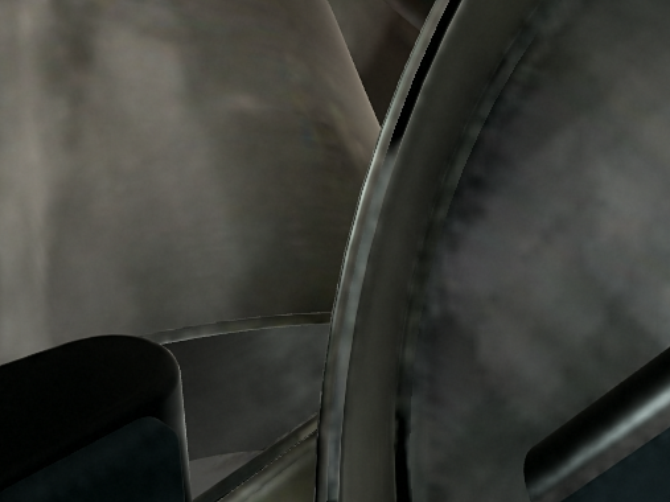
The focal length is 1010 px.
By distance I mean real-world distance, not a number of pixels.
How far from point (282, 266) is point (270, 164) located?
0.03m

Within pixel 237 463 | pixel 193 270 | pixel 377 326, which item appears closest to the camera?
pixel 377 326

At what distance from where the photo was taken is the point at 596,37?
160 millimetres

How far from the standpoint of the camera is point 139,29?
0.765ft

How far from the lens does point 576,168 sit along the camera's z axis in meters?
0.16

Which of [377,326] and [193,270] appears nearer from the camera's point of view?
[377,326]

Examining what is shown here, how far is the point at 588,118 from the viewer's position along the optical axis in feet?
0.52

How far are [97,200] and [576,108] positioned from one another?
0.10m

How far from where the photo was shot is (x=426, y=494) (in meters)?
0.16

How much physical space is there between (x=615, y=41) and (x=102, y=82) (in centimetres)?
11.4

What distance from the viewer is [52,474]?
0.09 m

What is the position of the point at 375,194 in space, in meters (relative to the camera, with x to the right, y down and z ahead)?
(0.004, -0.006, 0.108)

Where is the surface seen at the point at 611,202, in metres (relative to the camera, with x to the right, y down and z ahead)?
(0.044, -0.008, 0.158)

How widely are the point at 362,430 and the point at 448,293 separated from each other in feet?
0.14

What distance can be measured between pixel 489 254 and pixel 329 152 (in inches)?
3.72

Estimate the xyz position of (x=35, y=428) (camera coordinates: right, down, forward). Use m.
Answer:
(-0.026, 0.016, 0.094)

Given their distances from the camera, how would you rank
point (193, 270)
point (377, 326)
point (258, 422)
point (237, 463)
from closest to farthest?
point (377, 326), point (193, 270), point (237, 463), point (258, 422)

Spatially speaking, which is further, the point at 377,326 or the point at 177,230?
the point at 177,230

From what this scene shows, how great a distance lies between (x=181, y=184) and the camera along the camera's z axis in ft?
0.72

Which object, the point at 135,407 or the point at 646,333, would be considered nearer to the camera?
the point at 135,407

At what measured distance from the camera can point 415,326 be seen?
0.16m

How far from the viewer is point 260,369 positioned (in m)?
0.38
